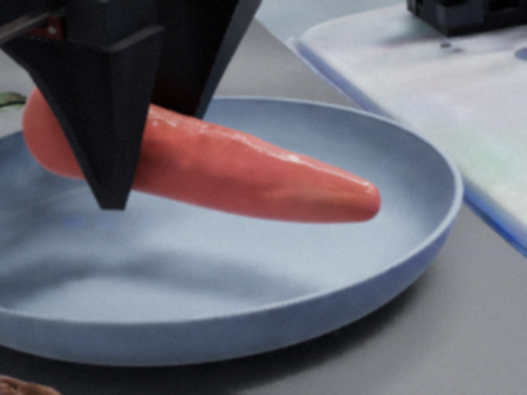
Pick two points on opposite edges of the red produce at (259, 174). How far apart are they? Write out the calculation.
Physical span ≈ 2.6 cm
Endpoints: (249, 217), (268, 142)
Span in pixels = sqrt((268 - 249)^2 + (217 - 142)^2) = 77 px
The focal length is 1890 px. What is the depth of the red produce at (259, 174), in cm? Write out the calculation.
Distance = focal length * physical span / span in pixels = 1890 * 2.6 / 77 = 63.8 cm
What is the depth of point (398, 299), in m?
0.64
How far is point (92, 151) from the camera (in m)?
0.65
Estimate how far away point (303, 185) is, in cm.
61.7
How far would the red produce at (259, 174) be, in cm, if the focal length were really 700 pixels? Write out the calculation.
Distance = focal length * physical span / span in pixels = 700 * 2.6 / 77 = 23.6 cm
